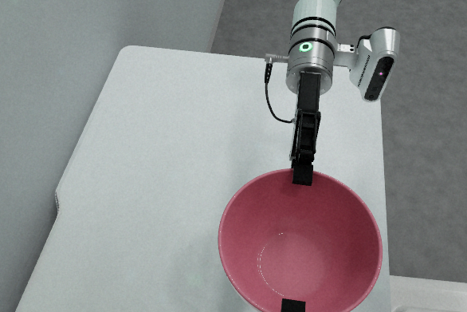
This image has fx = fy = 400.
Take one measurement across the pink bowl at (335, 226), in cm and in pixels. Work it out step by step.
Actual size ≈ 14.5 cm
Edge pixels: (217, 238), (382, 255)
Size in pixels = √((382 - 217)² + (255 - 238)²) = 166 px
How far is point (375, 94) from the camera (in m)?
0.521
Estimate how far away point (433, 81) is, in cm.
190.2
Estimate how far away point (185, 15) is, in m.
1.475
